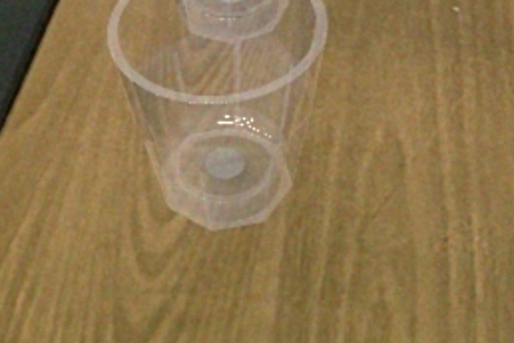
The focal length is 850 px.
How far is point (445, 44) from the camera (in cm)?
33.3
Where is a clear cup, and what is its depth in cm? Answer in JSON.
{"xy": [254, 66], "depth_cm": 29.0}
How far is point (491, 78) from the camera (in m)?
0.318
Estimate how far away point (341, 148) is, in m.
0.305
